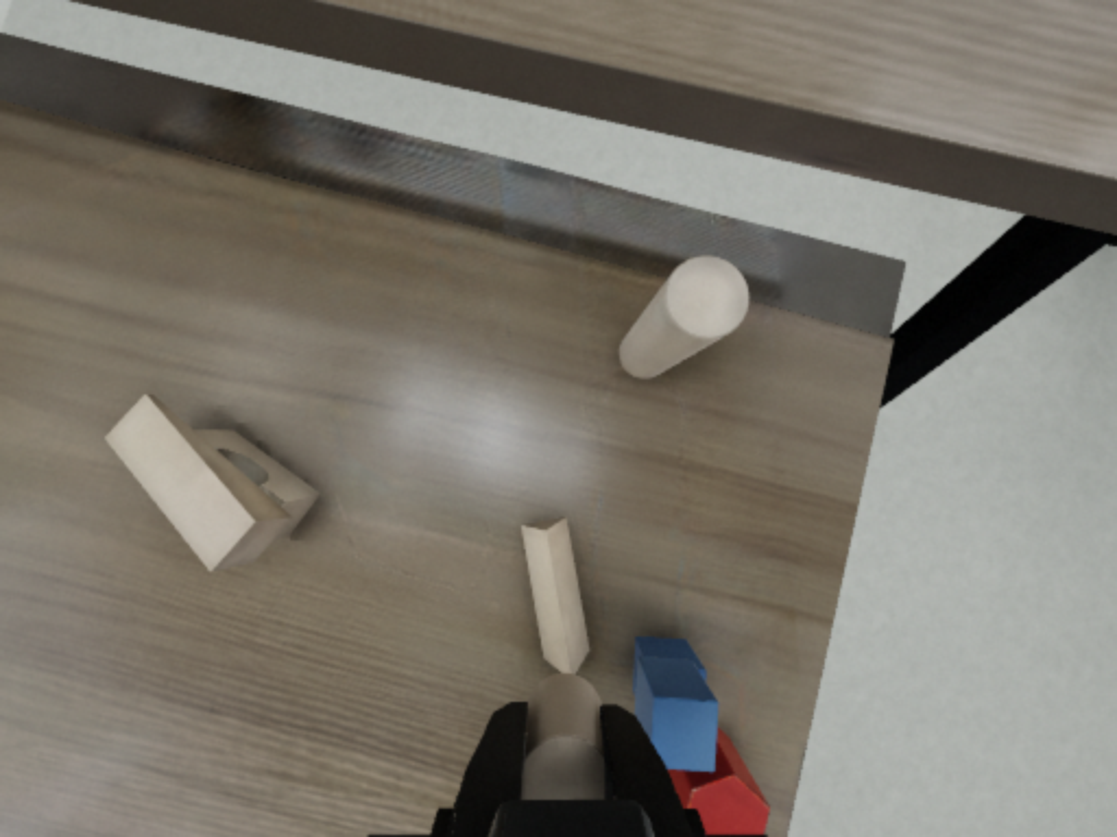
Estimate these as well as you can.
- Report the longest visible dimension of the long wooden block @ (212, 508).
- 0.095 m
